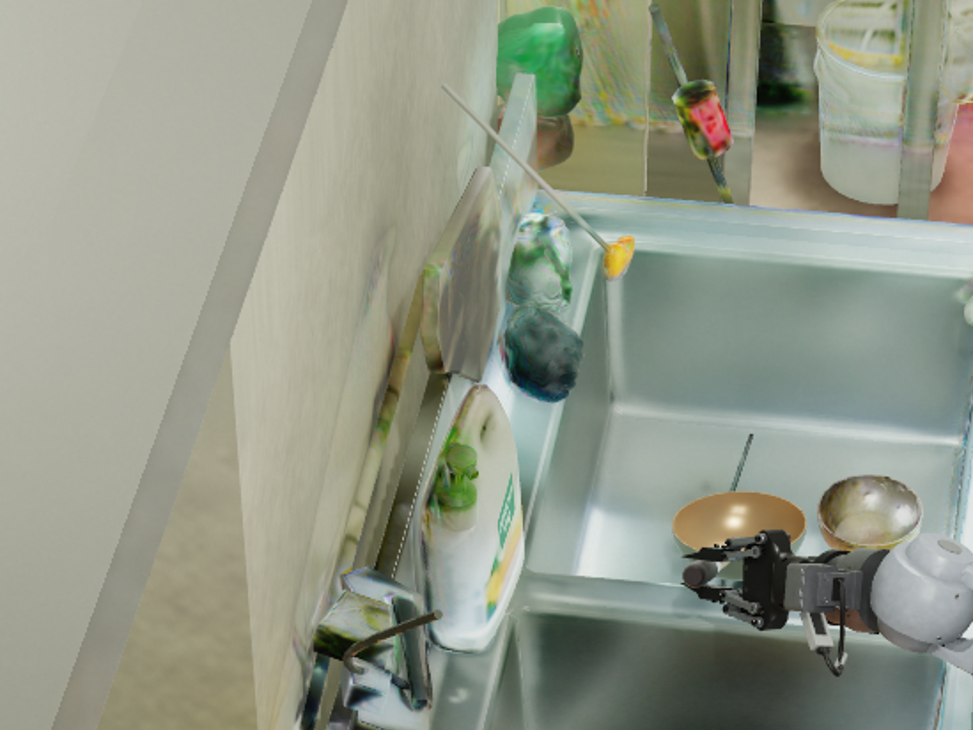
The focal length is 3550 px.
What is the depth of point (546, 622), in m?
3.39
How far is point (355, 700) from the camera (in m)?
3.05
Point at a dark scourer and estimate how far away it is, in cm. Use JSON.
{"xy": [530, 344], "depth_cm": 360.0}
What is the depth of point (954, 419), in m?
3.81
